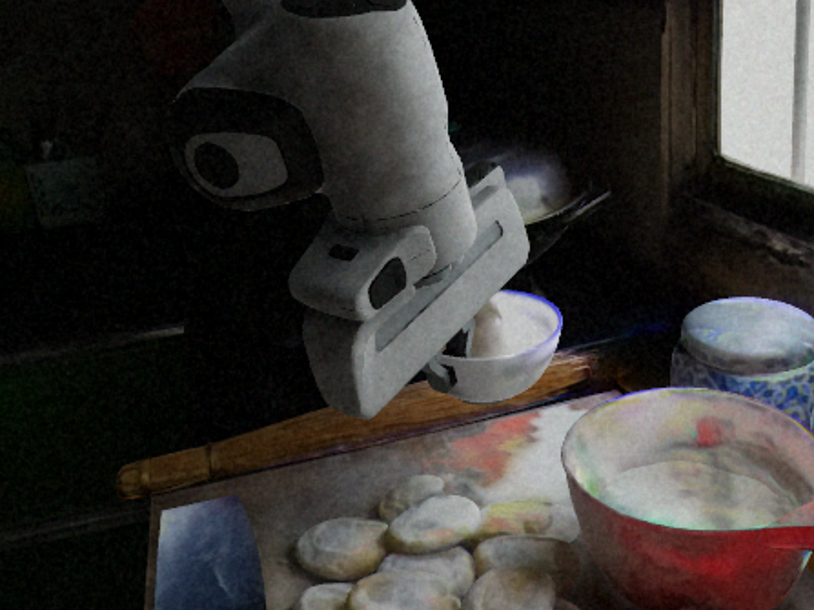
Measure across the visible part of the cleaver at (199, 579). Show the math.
True size ≈ 8.1 cm
Endpoints: (157, 579), (262, 579)
Apparent size = 262 - 157 = 105 px
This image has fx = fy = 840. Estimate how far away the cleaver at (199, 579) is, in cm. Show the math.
Depth = focal length · true size / apparent size = 840 · 8.1 / 105 = 64.8 cm
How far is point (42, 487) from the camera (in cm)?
135.1
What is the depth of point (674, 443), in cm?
62.8
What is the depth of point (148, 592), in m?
0.618
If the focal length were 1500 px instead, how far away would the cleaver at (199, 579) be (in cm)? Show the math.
Depth = focal length · true size / apparent size = 1500 · 8.1 / 105 = 115.7 cm
